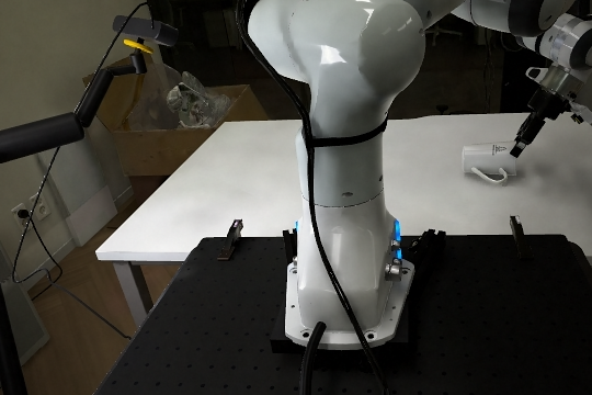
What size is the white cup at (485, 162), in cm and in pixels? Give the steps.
Physical span ≈ 12.8 cm
Endpoints: (461, 162), (516, 162)
Span in pixels = 516 - 461 = 55 px
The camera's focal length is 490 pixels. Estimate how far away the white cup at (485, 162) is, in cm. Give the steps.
Distance = focal length · physical span / span in pixels = 490 · 12.8 / 55 = 114.0 cm
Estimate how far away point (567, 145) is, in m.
1.342
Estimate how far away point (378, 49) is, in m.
0.458
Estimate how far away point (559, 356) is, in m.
0.607
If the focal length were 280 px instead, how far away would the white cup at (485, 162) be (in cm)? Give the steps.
Distance = focal length · physical span / span in pixels = 280 · 12.8 / 55 = 65.2 cm
